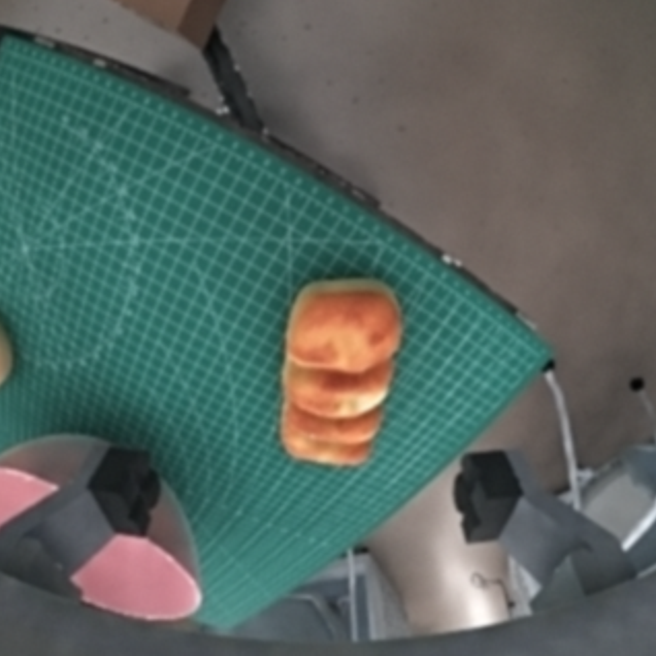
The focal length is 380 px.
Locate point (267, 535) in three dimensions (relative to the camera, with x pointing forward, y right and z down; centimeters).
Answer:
(32.8, -5.8, 19.8)

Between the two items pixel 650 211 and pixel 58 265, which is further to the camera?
pixel 650 211

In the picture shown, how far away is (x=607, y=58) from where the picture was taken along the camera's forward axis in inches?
28.47

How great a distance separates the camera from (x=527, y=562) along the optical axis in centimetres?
6.9

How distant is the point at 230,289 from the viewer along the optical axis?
0.728ft

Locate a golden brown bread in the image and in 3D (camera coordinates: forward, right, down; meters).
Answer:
(357, 331), at (0.185, 0.014, 0.001)

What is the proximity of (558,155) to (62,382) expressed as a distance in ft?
3.87

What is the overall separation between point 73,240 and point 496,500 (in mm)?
256

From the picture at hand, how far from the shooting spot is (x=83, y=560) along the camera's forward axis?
0.07 meters

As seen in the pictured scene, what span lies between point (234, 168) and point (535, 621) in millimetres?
216

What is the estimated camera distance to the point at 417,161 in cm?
89.4

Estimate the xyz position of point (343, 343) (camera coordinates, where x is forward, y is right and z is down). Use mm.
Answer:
(186, 8, 7)

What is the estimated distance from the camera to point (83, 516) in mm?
67

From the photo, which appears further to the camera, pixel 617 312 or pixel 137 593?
pixel 617 312

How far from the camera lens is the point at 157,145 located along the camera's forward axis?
183mm

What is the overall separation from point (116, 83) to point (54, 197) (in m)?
0.08

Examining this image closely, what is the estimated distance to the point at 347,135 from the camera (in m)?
0.86

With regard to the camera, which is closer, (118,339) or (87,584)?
(118,339)
